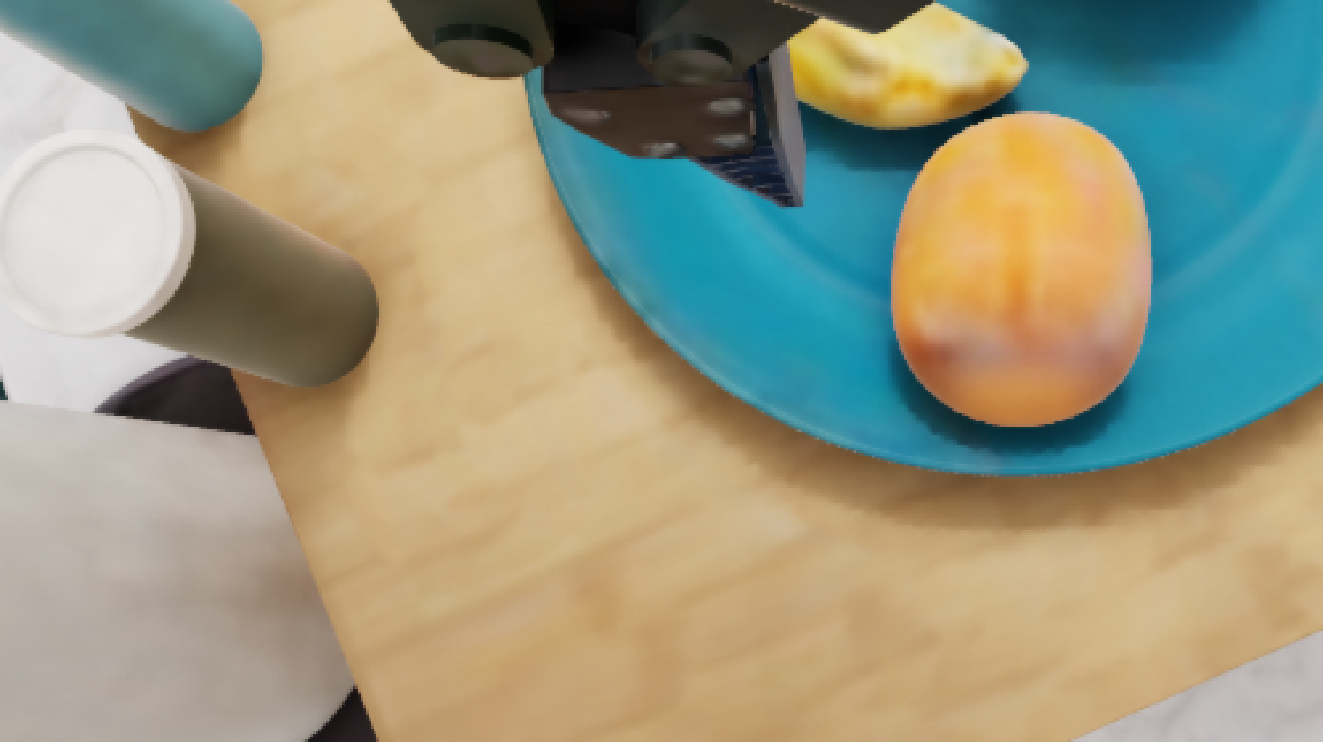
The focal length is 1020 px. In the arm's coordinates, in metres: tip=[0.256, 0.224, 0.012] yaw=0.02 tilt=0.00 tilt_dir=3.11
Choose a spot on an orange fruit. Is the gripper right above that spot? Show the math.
Orange fruit: at (971, 266)
Where the gripper would land: (1024, 238)
Gap right in the picture: about -0.011 m
Gap up in the picture: about -0.005 m
Picture right, in the arm's axes = (cos(yaw), sin(yaw)) = (cos(0.02), sin(0.02)) = (1.000, 0.020)
Picture up, in the arm's axes = (-sin(yaw), cos(yaw)) = (-0.020, 1.000)
Move = gap right * picture right + gap up * picture up = -0.011 * (1.000, 0.020) + (-0.005) * (-0.020, 1.000) = (-0.011, -0.005) m
Goal = tip + move = (0.256, 0.224) + (-0.011, -0.005) = (0.245, 0.219) m
Length of the move = sqrt((-0.011)^2 + (-0.005)^2) = 0.012 m
Lined up (within 0.02 m)? 0.012 < 0.02, so yes
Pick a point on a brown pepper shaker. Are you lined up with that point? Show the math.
Brown pepper shaker: at (279, 279)
Where the gripper would land: (1024, 238)
Gap right in the picture: about -0.171 m
Gap up in the picture: about 0.001 m
Picture right, in the arm's axes = (cos(yaw), sin(yaw)) = (cos(0.02), sin(0.02)) = (1.000, 0.020)
Picture up, in the arm's axes = (-sin(yaw), cos(yaw)) = (-0.020, 1.000)
Move = gap right * picture right + gap up * picture up = -0.171 * (1.000, 0.020) + 0.001 * (-0.020, 1.000) = (-0.171, -0.002) m
Goal = tip + move = (0.256, 0.224) + (-0.171, -0.002) = (0.085, 0.222) m
Length of the move = sqrt((-0.171)^2 + (-0.002)^2) = 0.171 m
Lined up (within 0.02 m)? 0.171 >= 0.02, so no
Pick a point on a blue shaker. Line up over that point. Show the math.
Blue shaker: at (112, 11)
Where the gripper would land: (1024, 238)
Gap right in the picture: about -0.211 m
Gap up in the picture: about 0.067 m
Picture right, in the arm's axes = (cos(yaw), sin(yaw)) = (cos(0.02), sin(0.02)) = (1.000, 0.020)
Picture up, in the arm's axes = (-sin(yaw), cos(yaw)) = (-0.020, 1.000)
Move = gap right * picture right + gap up * picture up = -0.211 * (1.000, 0.020) + 0.067 * (-0.020, 1.000) = (-0.212, 0.063) m
Goal = tip + move = (0.256, 0.224) + (-0.212, 0.063) = (0.044, 0.287) m
Length of the move = sqrt((-0.212)^2 + 0.063^2) = 0.221 m
Lined up before the move (within 0.02 m)? 0.221 >= 0.02, so no
